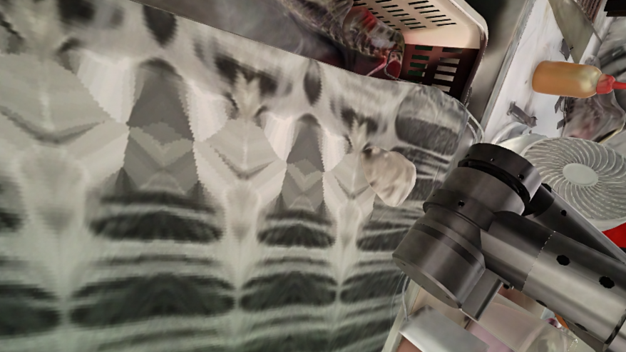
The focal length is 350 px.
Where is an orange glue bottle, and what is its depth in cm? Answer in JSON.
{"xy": [560, 73], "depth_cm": 64.5}
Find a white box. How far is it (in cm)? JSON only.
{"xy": [438, 336], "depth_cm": 60.3}
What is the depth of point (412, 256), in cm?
25.9
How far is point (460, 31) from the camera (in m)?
0.64
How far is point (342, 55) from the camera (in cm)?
61.9
